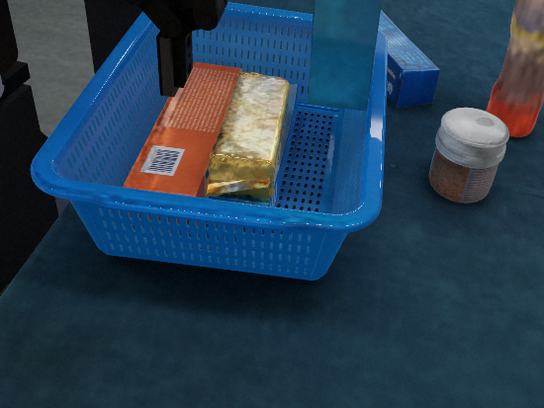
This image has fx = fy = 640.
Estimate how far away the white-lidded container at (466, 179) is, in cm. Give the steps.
Physical size ≈ 6.5 cm
Opposite edges: (430, 169), (490, 187)
Apparent size = √((490 - 430)² + (187 - 169)²) = 63 px
Depth = focal length × physical size / apparent size = 640 × 6.5 / 63 = 66.0 cm
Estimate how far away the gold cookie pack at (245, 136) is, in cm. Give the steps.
Physical size ≈ 6.0 cm
Opposite edges: (218, 131), (282, 143)
Apparent size = √((282 - 218)² + (143 - 131)²) = 65 px
Depth = focal length × physical size / apparent size = 640 × 6.0 / 65 = 59.1 cm
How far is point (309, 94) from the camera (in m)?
0.562
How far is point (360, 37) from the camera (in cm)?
52.6
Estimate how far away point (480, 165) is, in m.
0.643
